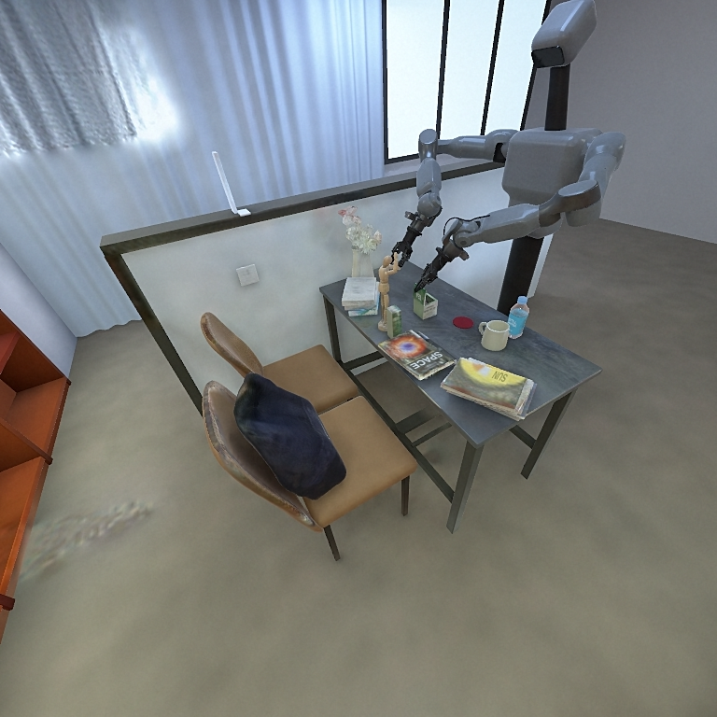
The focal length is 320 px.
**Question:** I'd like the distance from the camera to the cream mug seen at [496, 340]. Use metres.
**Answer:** 1.18

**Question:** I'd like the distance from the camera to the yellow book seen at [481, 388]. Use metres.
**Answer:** 0.92

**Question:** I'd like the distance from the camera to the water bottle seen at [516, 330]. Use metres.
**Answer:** 1.23

